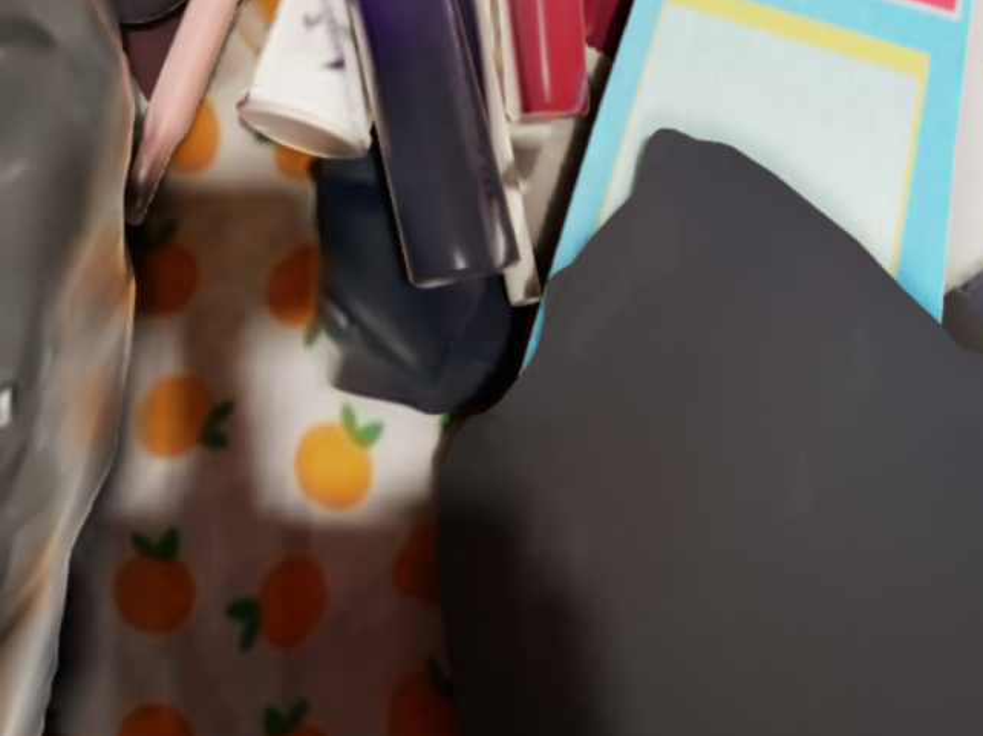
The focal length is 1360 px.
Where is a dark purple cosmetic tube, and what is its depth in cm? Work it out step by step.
Location: (447, 193)
Edge pixels: (379, 139), (485, 113)
Apparent size = √((485 - 379)² + (139 - 113)²) = 109 px
Physical size ≈ 2.2 cm
Distance from the camera = focal length × physical size / apparent size = 1360 × 2.2 / 109 = 27.4 cm
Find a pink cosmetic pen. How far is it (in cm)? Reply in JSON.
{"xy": [195, 40], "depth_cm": 28.7}
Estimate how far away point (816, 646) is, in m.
0.235
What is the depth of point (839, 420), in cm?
24.7
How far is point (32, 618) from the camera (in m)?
0.253
